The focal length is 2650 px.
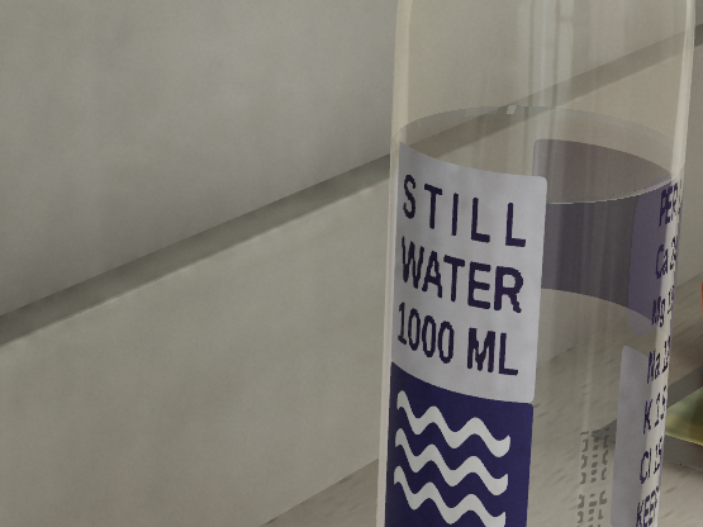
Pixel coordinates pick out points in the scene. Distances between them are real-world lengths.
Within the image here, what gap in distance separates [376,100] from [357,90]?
0.013m

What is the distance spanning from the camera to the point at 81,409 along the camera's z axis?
0.766m

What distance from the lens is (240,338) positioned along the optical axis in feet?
2.704

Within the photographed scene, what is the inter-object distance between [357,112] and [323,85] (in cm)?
2.4

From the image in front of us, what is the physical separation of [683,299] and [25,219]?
1.263 ft

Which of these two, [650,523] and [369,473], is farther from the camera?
[369,473]

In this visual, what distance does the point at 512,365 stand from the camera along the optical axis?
639 mm

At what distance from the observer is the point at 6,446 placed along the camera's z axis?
741 mm

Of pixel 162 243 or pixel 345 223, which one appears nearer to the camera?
pixel 162 243

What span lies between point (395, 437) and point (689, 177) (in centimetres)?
42.1

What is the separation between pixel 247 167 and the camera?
2.736ft

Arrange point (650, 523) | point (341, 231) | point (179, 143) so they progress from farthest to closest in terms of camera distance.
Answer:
point (341, 231) > point (179, 143) > point (650, 523)

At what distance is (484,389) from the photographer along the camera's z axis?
64.3 cm

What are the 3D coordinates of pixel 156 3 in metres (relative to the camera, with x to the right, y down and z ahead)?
(-0.057, -0.076, 0.777)

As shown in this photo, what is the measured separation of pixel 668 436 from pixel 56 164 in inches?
10.70

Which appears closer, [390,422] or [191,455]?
[390,422]

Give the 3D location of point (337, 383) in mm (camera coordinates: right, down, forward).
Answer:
(-5, 40, 877)

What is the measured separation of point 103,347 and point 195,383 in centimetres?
5.0

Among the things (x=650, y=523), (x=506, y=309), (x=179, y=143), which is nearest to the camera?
(x=506, y=309)

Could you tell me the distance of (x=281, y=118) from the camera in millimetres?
843

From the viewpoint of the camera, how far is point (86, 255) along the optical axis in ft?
2.549

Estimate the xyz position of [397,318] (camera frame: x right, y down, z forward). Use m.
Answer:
(0.011, 0.014, 0.658)

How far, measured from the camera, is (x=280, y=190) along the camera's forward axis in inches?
33.54
